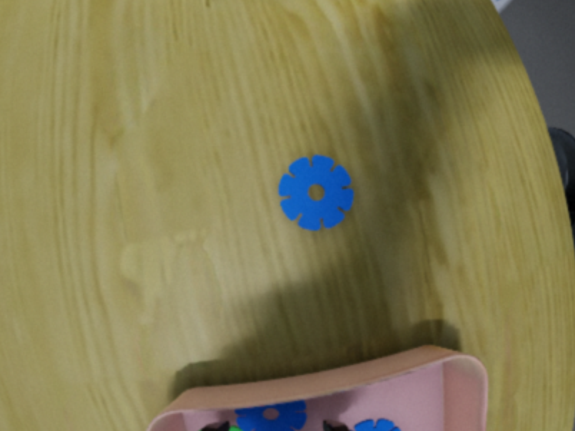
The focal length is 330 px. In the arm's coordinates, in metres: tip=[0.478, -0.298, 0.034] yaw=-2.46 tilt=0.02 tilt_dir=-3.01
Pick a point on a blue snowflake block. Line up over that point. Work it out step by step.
Blue snowflake block: at (298, 195)
Spot straight below the gripper: (274, 414)
Error right in the image ≈ 0.014 m
Error up in the image ≈ 0.129 m
Image right, in the arm's axes = (cos(yaw), sin(yaw)) = (cos(-2.46), sin(-2.46)) = (-0.777, -0.630)
Image up, in the arm's axes = (-sin(yaw), cos(yaw)) = (0.630, -0.777)
Move = error right × image right + error up × image up = 0.014 × (-0.777, -0.630) + 0.129 × (0.630, -0.777) = (0.070, -0.109) m
Target = tip + move = (0.478, -0.298) + (0.070, -0.109) = (0.548, -0.407) m
Distance to move = √(0.070² + (-0.109)²) = 0.130 m
Lined up already (within 0.02 m)? 0.130 ≥ 0.02, so no
